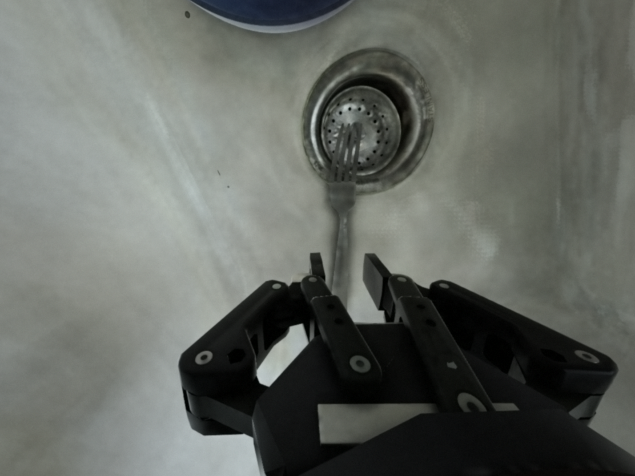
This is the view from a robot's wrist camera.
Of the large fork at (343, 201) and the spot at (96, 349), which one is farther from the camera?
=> large fork at (343, 201)
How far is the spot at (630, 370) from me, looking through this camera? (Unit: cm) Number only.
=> 22.5
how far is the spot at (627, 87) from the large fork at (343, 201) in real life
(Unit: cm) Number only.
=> 21.2
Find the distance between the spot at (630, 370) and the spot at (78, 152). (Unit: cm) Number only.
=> 44.3
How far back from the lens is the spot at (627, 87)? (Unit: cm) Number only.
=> 18.8
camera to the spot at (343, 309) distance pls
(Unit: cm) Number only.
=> 9.2
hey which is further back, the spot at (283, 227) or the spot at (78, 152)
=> spot at (283, 227)
